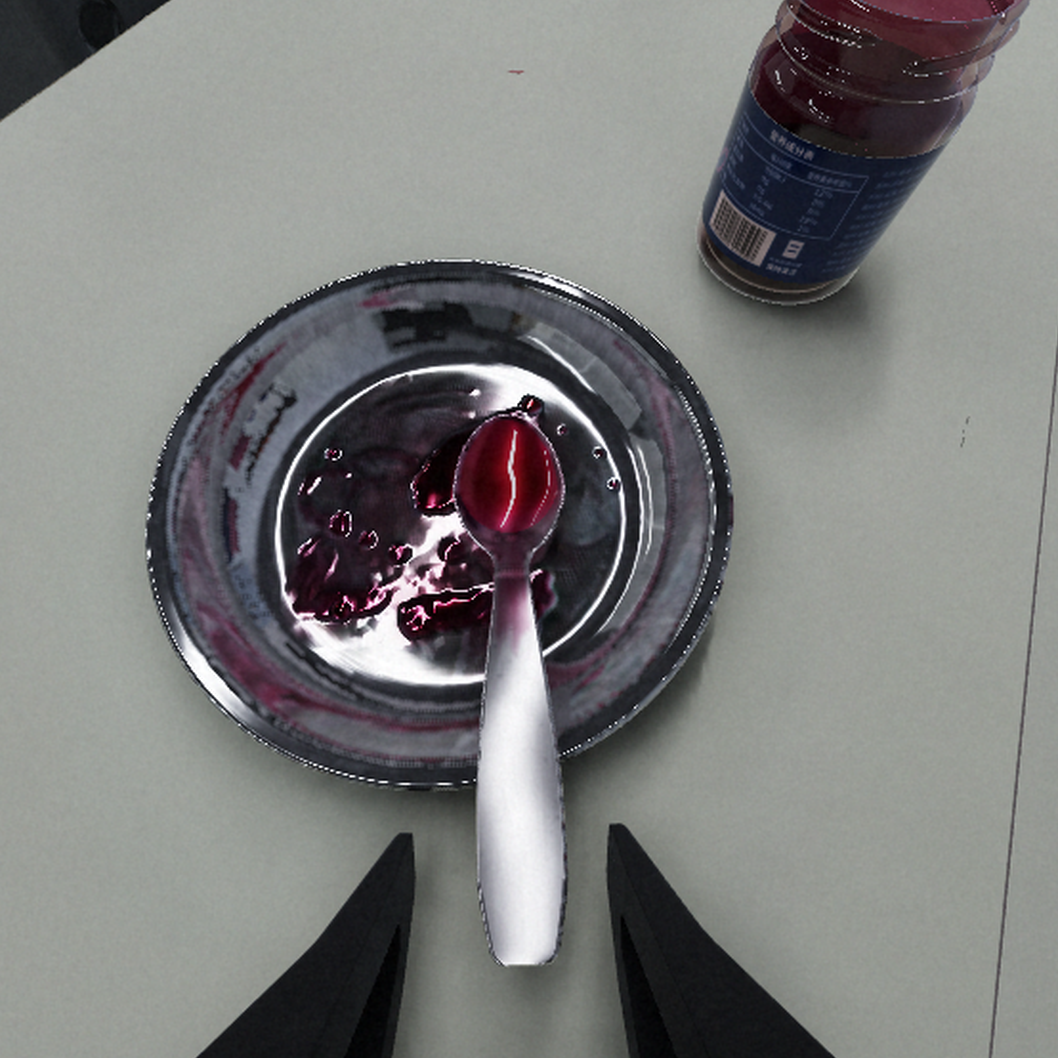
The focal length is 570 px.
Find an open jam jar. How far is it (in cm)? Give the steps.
Position in the image: (812, 98)
Endpoints: (752, 60), (940, 154)
Apparent size = √((940 - 752)² + (154 - 60)²) = 210 px
Physical size ≈ 5.5 cm
Distance = focal length · physical size / apparent size = 570 · 5.5 / 210 = 14.9 cm
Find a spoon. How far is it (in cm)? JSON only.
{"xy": [516, 459], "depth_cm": 16.4}
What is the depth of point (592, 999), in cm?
11.8
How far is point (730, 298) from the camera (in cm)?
19.9
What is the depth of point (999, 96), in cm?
25.1
